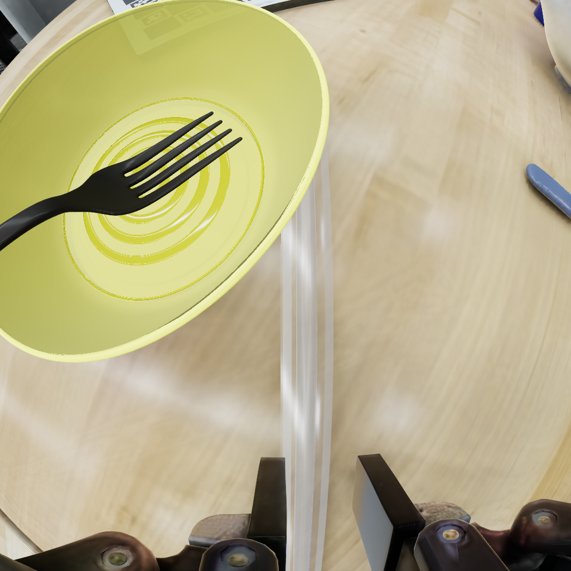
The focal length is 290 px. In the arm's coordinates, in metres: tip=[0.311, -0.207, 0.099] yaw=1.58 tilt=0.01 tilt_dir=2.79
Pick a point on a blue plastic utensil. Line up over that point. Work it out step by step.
Blue plastic utensil: pixel (559, 194)
Where the gripper would land: (316, 474)
Offset right in the image ≈ 0.134 m
Offset up in the image ≈ 0.112 m
Image right, in the arm's axes = (cos(yaw), sin(yaw)) = (cos(1.58), sin(1.58)) = (-0.009, 1.000)
Image up, in the arm's axes = (-sin(yaw), cos(yaw)) = (-1.000, -0.009)
Move = offset right × image right + offset up × image up = 0.134 × (-0.009, 1.000) + 0.112 × (-1.000, -0.009) = (-0.113, 0.133) m
Goal = tip + move = (0.311, -0.207) + (-0.113, 0.133) = (0.198, -0.074) m
Length of the move = √((-0.113)² + 0.133²) = 0.175 m
Already lined up (within 0.02 m)? 0.175 ≥ 0.02, so no
